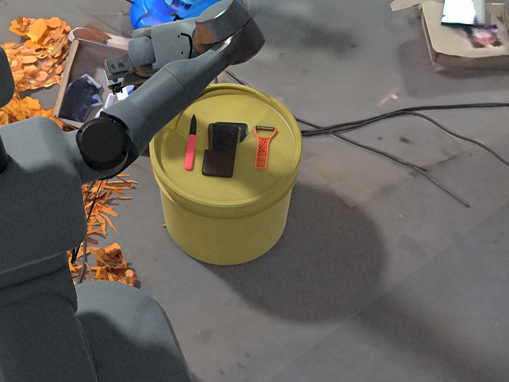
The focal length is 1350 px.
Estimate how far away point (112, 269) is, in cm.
322.0
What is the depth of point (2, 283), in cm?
260.7
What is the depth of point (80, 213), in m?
2.49
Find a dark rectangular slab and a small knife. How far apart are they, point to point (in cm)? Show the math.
Dark rectangular slab: pixel (228, 136), depth ≈ 312.5 cm
Small knife: pixel (189, 156), depth ≈ 309.2 cm
Gap in the image plane ≈ 9.9 cm
Depth gap = 312.5 − 309.2 = 3.3 cm
Straight-line distance = √(gap in the image plane² + depth gap²) = √(9.9² + 3.3²) = 10.4 cm
